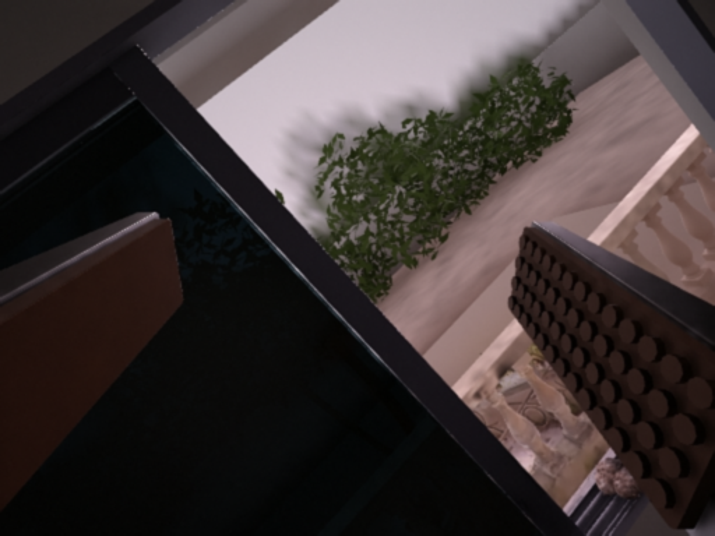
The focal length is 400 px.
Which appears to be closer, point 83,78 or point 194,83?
point 83,78

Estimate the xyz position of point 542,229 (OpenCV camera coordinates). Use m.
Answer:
(0.038, -0.008, 0.082)

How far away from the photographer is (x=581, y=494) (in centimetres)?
85.4

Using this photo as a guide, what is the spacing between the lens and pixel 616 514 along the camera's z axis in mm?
762

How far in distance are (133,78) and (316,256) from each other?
0.387 metres

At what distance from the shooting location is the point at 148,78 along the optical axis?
2.027 feet

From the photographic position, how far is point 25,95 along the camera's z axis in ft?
1.844

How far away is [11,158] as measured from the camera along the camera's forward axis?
57.5 centimetres

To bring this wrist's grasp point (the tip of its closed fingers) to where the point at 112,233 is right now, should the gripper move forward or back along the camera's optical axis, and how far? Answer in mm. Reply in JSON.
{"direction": "back", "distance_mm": 29}

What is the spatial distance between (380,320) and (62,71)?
1.962 ft

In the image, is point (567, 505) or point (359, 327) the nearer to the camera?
point (359, 327)

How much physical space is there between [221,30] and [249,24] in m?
0.155

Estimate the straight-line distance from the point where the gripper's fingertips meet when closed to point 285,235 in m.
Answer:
0.562

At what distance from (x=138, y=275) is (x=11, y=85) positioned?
2.311ft

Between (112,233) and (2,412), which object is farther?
(112,233)

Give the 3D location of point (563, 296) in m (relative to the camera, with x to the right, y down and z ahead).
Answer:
(0.036, 0.005, 0.070)

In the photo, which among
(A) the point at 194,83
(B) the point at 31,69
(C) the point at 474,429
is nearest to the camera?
(B) the point at 31,69

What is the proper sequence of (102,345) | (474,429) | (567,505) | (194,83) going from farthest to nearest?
1. (194,83)
2. (567,505)
3. (474,429)
4. (102,345)

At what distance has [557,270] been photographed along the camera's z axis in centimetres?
7.0

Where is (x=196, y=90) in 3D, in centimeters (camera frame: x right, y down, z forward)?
(-68.9, -76.1, 171.9)

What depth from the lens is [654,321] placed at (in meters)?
0.049

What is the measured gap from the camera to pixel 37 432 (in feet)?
0.165

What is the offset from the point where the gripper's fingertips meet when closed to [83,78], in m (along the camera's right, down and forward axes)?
(-0.403, -0.275, 0.494)

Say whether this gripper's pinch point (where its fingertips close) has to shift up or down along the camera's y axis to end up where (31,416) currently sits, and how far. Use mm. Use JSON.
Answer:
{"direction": "down", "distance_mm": 24}

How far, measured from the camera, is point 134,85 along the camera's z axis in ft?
2.011
